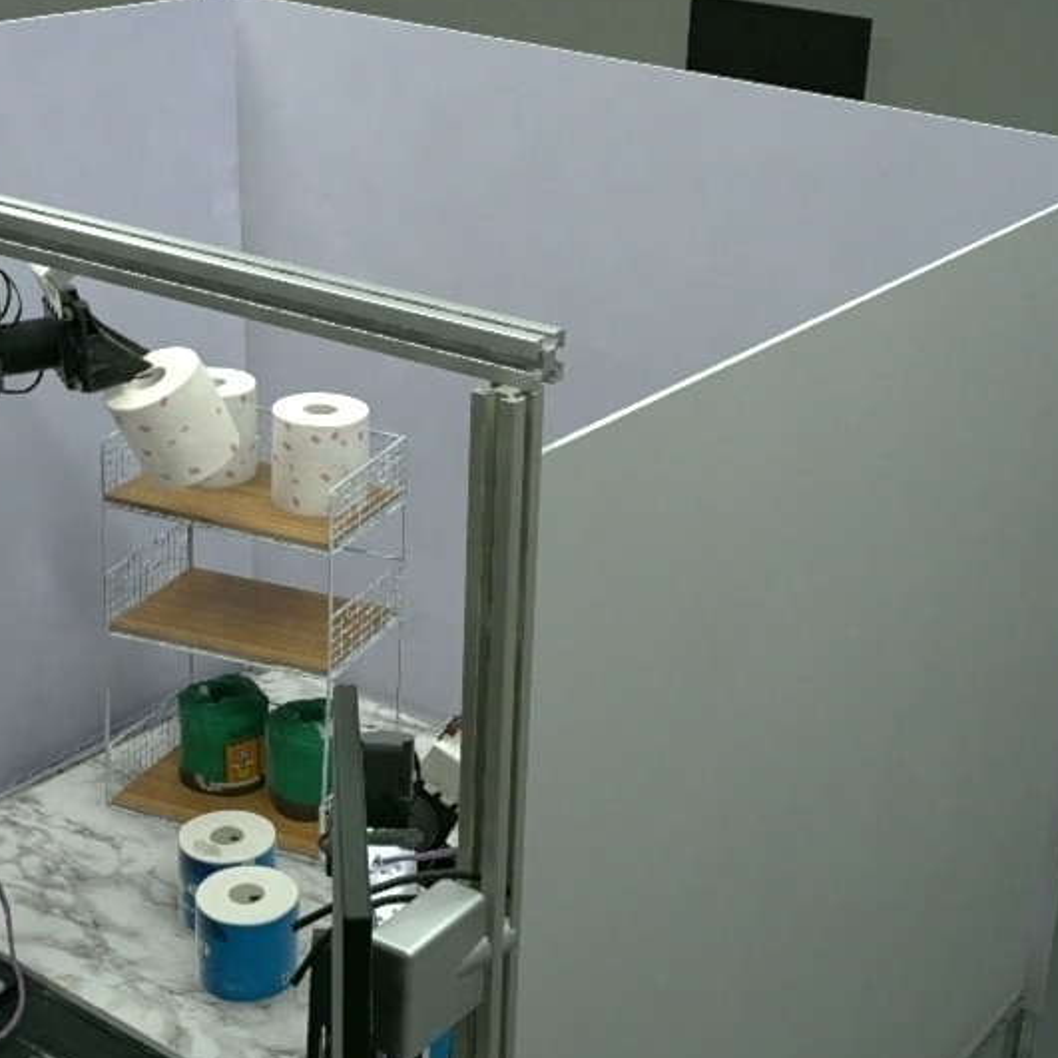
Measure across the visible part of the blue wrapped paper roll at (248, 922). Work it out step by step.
True size ≈ 14.5 cm
Edge pixels: (248, 866), (248, 1001)
Apparent size = 1001 − 866 = 135 px
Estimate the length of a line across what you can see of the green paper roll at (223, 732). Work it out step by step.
True size ≈ 15.6 cm
Edge pixels: (223, 673), (223, 796)
Apparent size = 796 − 673 = 123 px
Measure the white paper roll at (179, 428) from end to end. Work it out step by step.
True size ≈ 13.7 cm
Edge pixels: (146, 370), (208, 477)
Apparent size = √((208 − 146)² + (477 − 370)²) = 124 px
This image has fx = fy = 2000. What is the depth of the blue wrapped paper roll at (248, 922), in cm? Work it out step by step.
Distance = focal length × true size / apparent size = 2000 × 14.5 / 135 = 214.8 cm
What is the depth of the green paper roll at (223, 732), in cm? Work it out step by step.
Distance = focal length × true size / apparent size = 2000 × 15.6 / 123 = 253.7 cm
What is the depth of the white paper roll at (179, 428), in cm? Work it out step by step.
Distance = focal length × true size / apparent size = 2000 × 13.7 / 124 = 221.0 cm
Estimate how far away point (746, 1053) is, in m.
1.622
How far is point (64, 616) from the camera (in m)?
2.588
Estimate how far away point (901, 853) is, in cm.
181.9
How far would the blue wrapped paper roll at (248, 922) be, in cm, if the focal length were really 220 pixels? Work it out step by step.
Distance = focal length × true size / apparent size = 220 × 14.5 / 135 = 23.6 cm
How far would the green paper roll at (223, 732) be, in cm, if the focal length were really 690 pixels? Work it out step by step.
Distance = focal length × true size / apparent size = 690 × 15.6 / 123 = 87.5 cm
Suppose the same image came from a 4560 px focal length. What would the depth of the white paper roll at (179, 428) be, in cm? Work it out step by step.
Distance = focal length × true size / apparent size = 4560 × 13.7 / 124 = 503.8 cm
